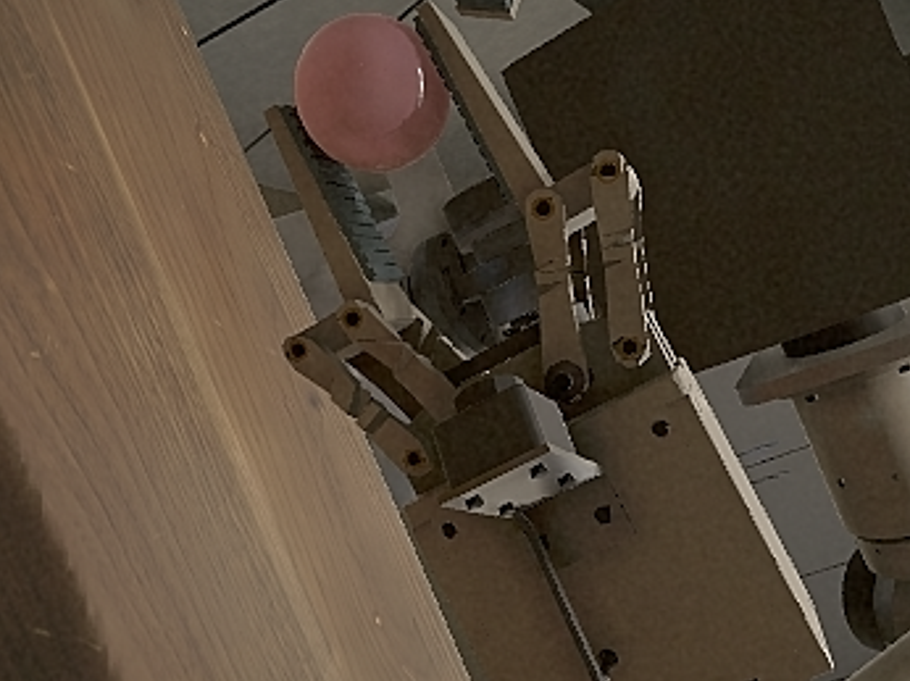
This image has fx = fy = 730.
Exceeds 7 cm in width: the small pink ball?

no

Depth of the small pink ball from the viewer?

about 18.2 cm

